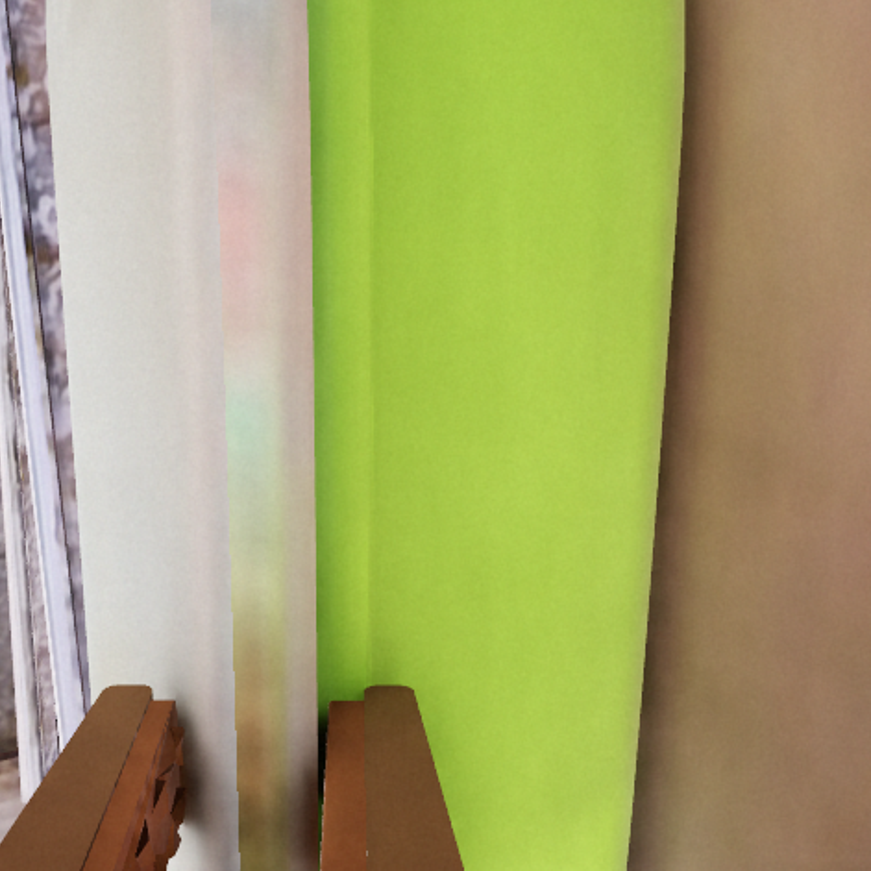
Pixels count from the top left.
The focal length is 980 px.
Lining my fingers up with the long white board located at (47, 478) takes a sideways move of 14.0 centimeters left.
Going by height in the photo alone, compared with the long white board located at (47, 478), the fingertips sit lower.
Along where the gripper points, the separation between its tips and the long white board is 37.4 centimeters.
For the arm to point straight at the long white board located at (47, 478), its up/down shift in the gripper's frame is 8.6 centimeters down.
